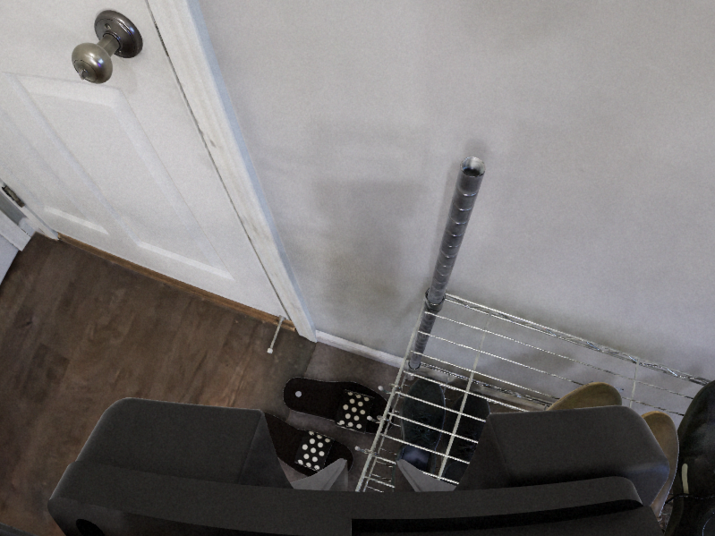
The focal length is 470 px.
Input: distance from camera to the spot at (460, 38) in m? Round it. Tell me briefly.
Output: The spot at (460, 38) sits about 0.32 m away.
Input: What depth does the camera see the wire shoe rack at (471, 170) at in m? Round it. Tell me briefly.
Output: Close to 0.40 m.
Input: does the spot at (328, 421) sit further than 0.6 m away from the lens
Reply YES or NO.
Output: YES.
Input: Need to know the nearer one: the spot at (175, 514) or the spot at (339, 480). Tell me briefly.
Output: The spot at (175, 514) is nearer.
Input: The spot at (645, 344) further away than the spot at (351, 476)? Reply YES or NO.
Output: NO.
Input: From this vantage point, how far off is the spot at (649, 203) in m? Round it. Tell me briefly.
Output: Approximately 0.39 m.
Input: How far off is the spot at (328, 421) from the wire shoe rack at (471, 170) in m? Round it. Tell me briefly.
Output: I'd say 0.90 m.
